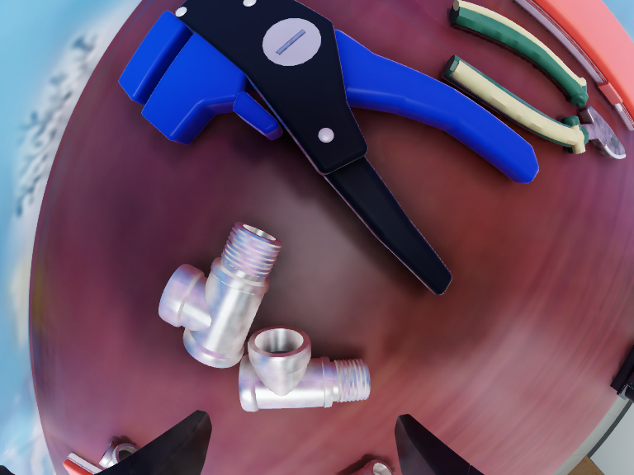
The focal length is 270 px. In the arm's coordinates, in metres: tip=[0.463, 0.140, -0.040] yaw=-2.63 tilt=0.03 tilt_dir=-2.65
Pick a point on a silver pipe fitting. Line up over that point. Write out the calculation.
Silver pipe fitting: pixel (268, 364)
Where the gripper would land: (302, 403)
Gap right in the image ≈ -0.011 m
Gap up in the image ≈ 0.022 m
Image right, in the arm's axes = (cos(yaw), sin(yaw)) = (cos(-2.63), sin(-2.63)) = (-0.872, -0.490)
Image up, in the arm's axes = (-sin(yaw), cos(yaw)) = (0.490, -0.872)
Move = gap right × image right + gap up × image up = -0.011 × (-0.872, -0.490) + 0.022 × (0.490, -0.872) = (0.020, -0.014) m
Target = tip + move = (0.463, 0.140) + (0.020, -0.014) = (0.483, 0.126) m
Distance to move = √(0.020² + (-0.014)²) = 0.024 m
Already lined up (within 0.02 m)? 0.024 ≥ 0.02, so no
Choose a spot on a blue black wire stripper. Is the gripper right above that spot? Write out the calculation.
Blue black wire stripper: pixel (172, 75)
Where the gripper would land: (302, 403)
Gap right in the image ≈ -0.047 m
Gap up in the image ≈ 0.129 m
Image right, in the arm's axes = (cos(yaw), sin(yaw)) = (cos(-2.63), sin(-2.63)) = (-0.872, -0.490)
Image up, in the arm's axes = (-sin(yaw), cos(yaw)) = (0.490, -0.872)
Move = gap right × image right + gap up × image up = -0.047 × (-0.872, -0.490) + 0.129 × (0.490, -0.872) = (0.104, -0.089) m
Target = tip + move = (0.463, 0.140) + (0.104, -0.089) = (0.567, 0.051) m
Distance to move = √(0.104² + (-0.089)²) = 0.137 m
Lined up (within 0.02 m)? 0.137 ≥ 0.02, so no
